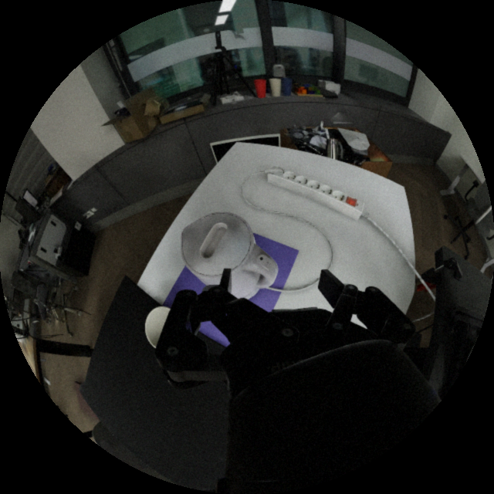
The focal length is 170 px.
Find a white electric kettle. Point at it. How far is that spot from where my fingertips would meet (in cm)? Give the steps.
Where the fingertips would meet: pixel (275, 273), depth ≈ 16.9 cm
White electric kettle: pixel (247, 262), depth ≈ 24.6 cm
Ahead = object depth - fingertip depth = 24.6 - 16.9 = 7.7 cm
Right of the fingertips ≈ -2.8 cm
Down from the fingertips ≈ -0.5 cm
Distance = sqrt(ahead^2 + right^2 + down^2) = sqrt(7.7^2 + (-2.8)^2 + (-0.5)^2) = 8.2 cm
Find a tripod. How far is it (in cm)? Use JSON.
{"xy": [220, 59], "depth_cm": 67.6}
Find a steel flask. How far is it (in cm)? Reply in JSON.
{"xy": [331, 154], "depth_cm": 94.3}
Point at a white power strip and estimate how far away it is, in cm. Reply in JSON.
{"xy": [321, 194], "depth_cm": 45.8}
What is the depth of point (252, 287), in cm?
35.0
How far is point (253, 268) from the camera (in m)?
0.25
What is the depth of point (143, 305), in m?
0.41
